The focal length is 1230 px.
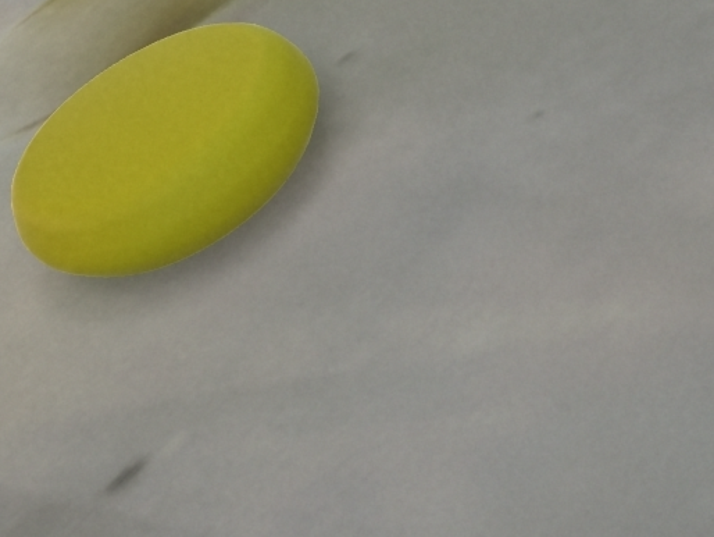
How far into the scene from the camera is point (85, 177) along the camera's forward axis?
0.30 metres

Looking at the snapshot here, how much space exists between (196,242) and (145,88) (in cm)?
5.0

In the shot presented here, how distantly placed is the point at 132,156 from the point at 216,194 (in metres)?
0.03

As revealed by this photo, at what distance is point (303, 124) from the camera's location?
303 millimetres

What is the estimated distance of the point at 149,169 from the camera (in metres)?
0.29

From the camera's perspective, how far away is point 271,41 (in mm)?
317

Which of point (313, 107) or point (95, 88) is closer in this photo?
point (313, 107)

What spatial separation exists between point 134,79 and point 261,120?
0.170 feet

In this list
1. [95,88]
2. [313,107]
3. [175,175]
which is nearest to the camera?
[175,175]

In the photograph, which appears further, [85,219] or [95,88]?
[95,88]

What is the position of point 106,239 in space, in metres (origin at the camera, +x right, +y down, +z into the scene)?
(-0.059, -0.007, 0.292)

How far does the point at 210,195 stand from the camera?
28.8cm

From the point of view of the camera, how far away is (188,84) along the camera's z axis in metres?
0.31

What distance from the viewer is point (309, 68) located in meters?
0.32

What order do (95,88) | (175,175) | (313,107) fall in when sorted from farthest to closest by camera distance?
(95,88), (313,107), (175,175)

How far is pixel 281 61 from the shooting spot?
308 millimetres

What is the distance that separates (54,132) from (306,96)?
0.07 m

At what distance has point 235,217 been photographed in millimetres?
295

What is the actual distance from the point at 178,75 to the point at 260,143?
0.04 metres

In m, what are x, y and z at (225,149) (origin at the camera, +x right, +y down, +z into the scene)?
(-0.031, -0.028, 0.289)

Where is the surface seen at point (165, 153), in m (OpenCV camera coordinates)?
(-0.046, -0.027, 0.292)
